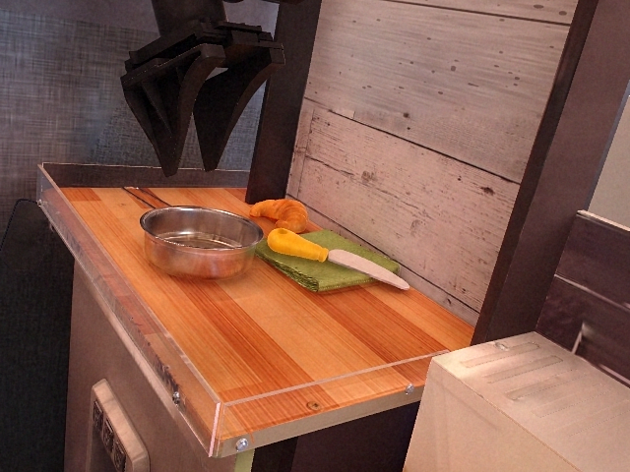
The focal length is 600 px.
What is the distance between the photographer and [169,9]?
1.535 feet

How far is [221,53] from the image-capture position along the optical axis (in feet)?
1.451

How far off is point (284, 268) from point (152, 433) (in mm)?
164

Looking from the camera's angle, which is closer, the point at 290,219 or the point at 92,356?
the point at 92,356

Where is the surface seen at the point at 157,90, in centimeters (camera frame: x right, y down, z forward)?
(-12.6, -11.7, 48.6)

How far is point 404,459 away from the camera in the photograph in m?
0.414

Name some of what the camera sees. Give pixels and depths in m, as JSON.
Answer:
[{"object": "silver metal saucepan", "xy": [231, 242], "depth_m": 0.535}, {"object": "orange croissant", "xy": [283, 208], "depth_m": 0.613}, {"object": "toy knife", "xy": [279, 240], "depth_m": 0.517}]

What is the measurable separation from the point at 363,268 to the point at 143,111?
226 millimetres

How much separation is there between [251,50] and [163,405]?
0.913 ft

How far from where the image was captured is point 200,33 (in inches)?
17.38

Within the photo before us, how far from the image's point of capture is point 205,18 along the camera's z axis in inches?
17.59

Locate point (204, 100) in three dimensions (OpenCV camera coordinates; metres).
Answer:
(-0.098, -0.120, 0.536)

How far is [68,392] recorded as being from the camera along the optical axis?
24.69 inches

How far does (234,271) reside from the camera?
0.472 metres

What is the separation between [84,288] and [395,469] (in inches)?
12.81

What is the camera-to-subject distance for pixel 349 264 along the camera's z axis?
0.520m

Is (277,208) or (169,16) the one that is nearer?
(169,16)

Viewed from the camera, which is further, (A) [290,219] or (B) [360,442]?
(A) [290,219]
